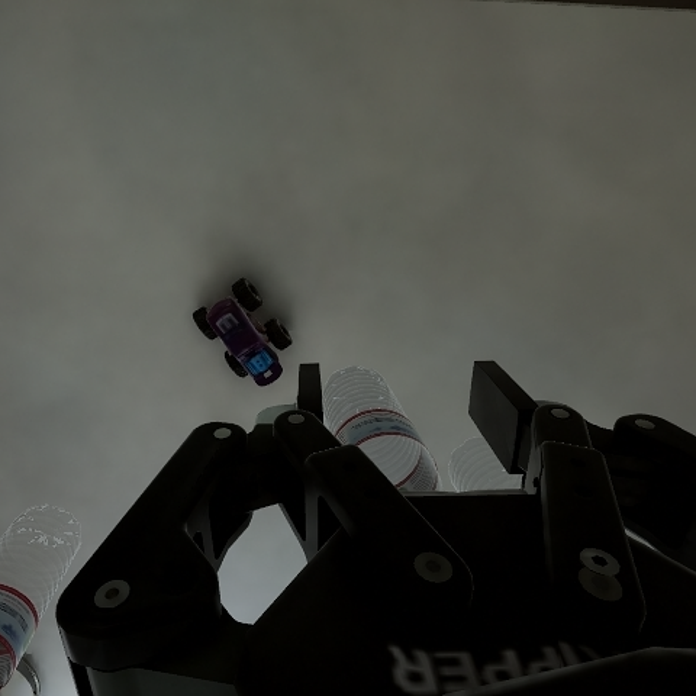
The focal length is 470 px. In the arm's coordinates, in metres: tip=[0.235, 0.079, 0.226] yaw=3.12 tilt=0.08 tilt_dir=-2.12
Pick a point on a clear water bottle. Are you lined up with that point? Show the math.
Clear water bottle: pixel (21, 580)
Where the gripper would land: (330, 279)
Offset right in the picture ~ -0.243 m
Offset up in the picture ~ -0.208 m
Picture right, in the arm's axes = (cos(yaw), sin(yaw)) = (cos(3.12), sin(3.12)) = (-1.000, 0.022)
Picture up, in the arm's axes = (-sin(yaw), cos(yaw)) = (-0.022, -1.000)
Move = offset right * picture right + offset up * picture up = -0.243 * (-1.000, 0.022) + (-0.208) * (-0.022, -1.000) = (0.248, 0.203) m
Goal = tip + move = (0.235, 0.079) + (0.248, 0.203) = (0.483, 0.282) m
Length of the move = sqrt(0.248**2 + 0.203**2) = 0.320 m
Lined up (within 0.02 m)? 0.320 >= 0.02, so no
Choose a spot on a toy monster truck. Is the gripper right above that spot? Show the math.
Toy monster truck: pixel (237, 341)
Where the gripper would land: (330, 279)
Offset right in the picture ~ -0.075 m
Offset up in the picture ~ -0.038 m
Picture right, in the arm's axes = (cos(yaw), sin(yaw)) = (cos(3.12), sin(3.12)) = (-1.000, 0.022)
Picture up, in the arm's axes = (-sin(yaw), cos(yaw)) = (-0.022, -1.000)
Move = offset right * picture right + offset up * picture up = -0.075 * (-1.000, 0.022) + (-0.038) * (-0.022, -1.000) = (0.076, 0.036) m
Goal = tip + move = (0.235, 0.079) + (0.076, 0.036) = (0.311, 0.115) m
Length of the move = sqrt(0.076**2 + 0.036**2) = 0.084 m
Lined up (within 0.02 m)? 0.084 >= 0.02, so no
